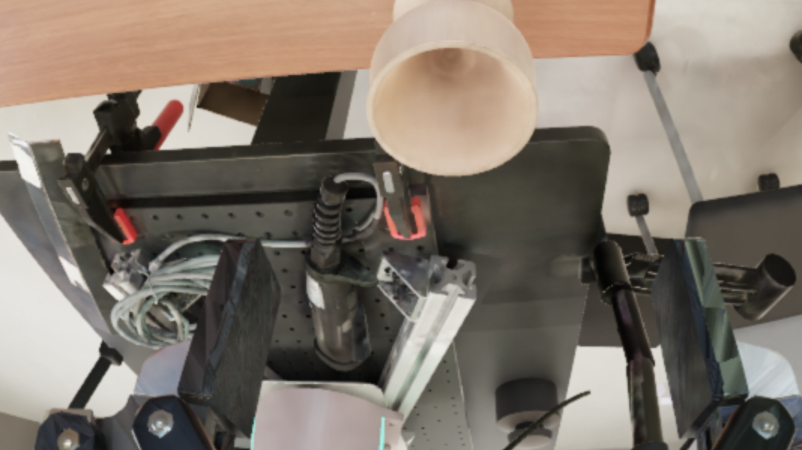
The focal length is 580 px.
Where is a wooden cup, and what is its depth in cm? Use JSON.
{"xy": [458, 38], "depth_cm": 14.2}
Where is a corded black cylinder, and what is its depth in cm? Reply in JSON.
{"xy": [344, 344], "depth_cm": 51.4}
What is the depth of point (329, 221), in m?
0.410
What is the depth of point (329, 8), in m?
0.309
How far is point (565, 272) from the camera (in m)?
0.529
